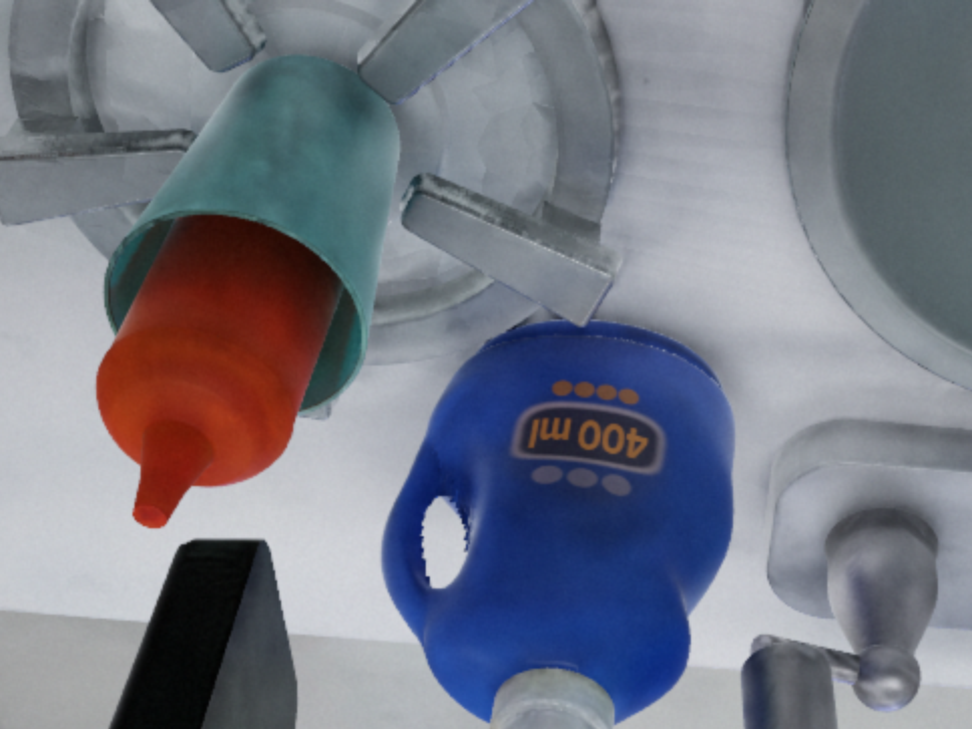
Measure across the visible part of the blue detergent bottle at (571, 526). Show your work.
Real span: about 7.4 cm
Opposite edges: (409, 469), (714, 578)
Span in the image = sqrt((714 - 409)^2 + (578 - 469)^2) = 324 px
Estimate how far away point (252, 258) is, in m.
0.305
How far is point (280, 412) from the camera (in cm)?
29.6
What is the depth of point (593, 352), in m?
0.391
